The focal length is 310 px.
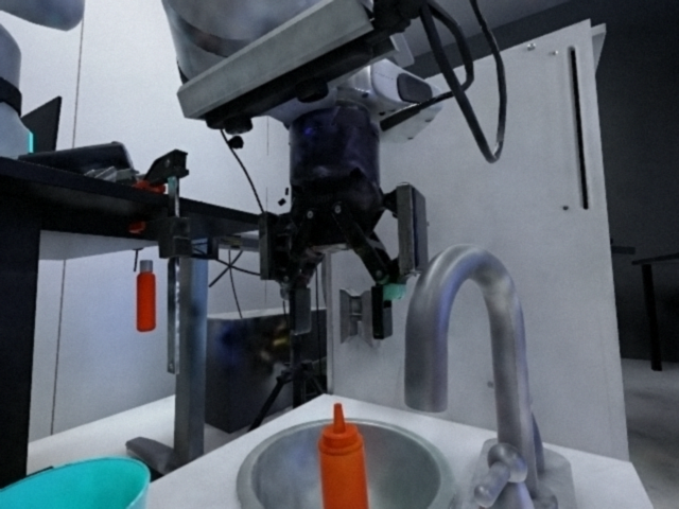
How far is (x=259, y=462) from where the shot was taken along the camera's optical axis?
0.839 ft

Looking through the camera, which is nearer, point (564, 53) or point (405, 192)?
point (405, 192)

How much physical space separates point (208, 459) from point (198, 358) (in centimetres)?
85.0

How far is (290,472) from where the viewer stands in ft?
0.932

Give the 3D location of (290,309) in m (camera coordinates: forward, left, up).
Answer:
(0.254, 0.040, -0.045)

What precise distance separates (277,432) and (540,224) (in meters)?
0.323

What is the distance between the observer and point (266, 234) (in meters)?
0.266

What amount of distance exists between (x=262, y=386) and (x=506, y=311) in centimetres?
137.6

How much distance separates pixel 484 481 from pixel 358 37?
20.8 cm

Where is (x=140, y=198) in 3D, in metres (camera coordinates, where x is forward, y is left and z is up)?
(0.345, 0.221, 0.062)

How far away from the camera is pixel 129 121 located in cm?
156.4

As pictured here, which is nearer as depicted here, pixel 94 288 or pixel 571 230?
pixel 571 230

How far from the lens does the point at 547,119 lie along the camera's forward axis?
294mm

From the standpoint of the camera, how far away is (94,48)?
1.445 meters

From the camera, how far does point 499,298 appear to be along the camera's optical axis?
0.183 metres

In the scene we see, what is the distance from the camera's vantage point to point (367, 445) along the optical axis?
0.309 m
